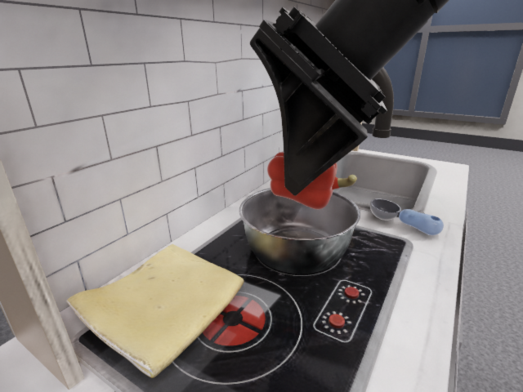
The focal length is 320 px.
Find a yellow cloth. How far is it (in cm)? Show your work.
Position in the image: (173, 305)
Edges: (106, 344), (195, 255)
Apparent span = sqrt((195 - 106)**2 + (344 - 255)**2) = 126 px
Physical span ~ 10.7 cm
Distance from the camera = focal length * physical span / apparent span = 320 * 10.7 / 126 = 27.2 cm
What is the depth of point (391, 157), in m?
0.614
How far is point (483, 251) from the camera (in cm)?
143.5
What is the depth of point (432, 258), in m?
0.326
